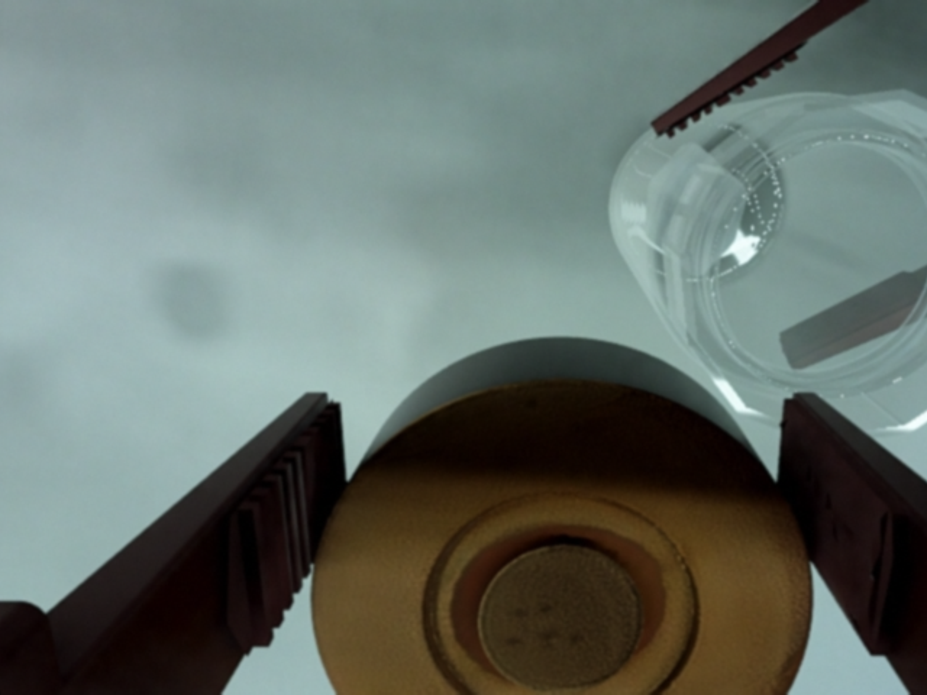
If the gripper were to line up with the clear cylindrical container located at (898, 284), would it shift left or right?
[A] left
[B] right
[B] right
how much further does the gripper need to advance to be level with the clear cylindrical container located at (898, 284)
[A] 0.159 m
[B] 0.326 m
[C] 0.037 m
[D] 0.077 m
[D] 0.077 m
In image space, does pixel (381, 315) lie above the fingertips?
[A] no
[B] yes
[B] yes
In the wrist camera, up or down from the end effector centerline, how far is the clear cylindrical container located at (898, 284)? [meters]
up 0.017 m
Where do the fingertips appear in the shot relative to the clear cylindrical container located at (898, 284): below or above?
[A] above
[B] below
[B] below
